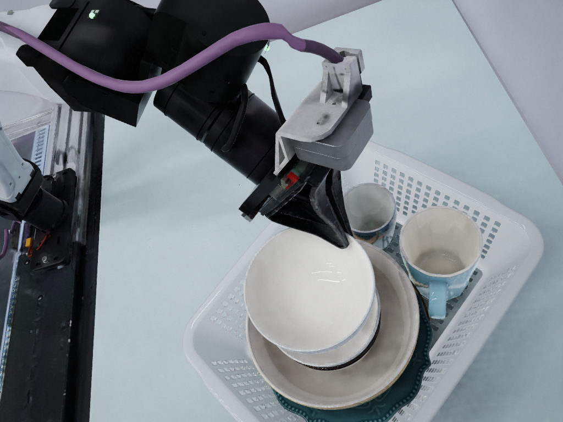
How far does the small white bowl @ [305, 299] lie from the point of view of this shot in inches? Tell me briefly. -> Around 17.4 inches.
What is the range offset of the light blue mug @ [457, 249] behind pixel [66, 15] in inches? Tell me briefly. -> Something like 8.5 inches.
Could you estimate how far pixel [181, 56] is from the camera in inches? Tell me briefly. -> About 11.3 inches from the camera.
